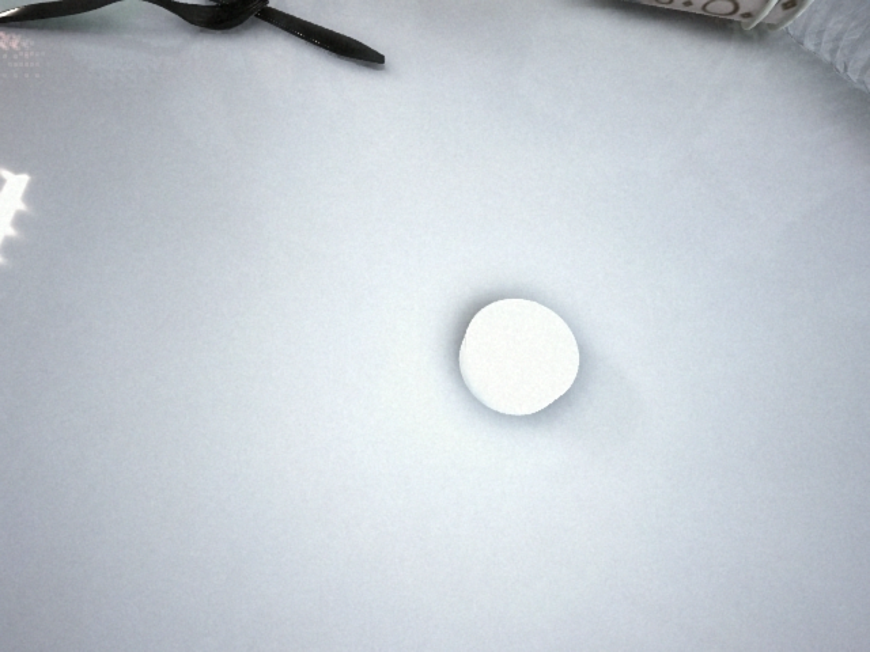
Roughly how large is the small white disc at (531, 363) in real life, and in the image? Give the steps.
True size ≈ 2.8 cm
Edges: (466, 331), (571, 384)
Size in pixels = sqrt((571 - 466)^2 + (384 - 331)^2) = 118 px
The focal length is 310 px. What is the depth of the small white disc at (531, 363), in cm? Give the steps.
Depth = focal length * true size / size in pixels = 310 * 2.8 / 118 = 7.4 cm
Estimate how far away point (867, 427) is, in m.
0.083
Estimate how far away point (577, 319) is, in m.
0.095
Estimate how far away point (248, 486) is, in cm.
7.2
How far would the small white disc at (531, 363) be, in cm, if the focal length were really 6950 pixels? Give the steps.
Depth = focal length * true size / size in pixels = 6950 * 2.8 / 118 = 164.9 cm
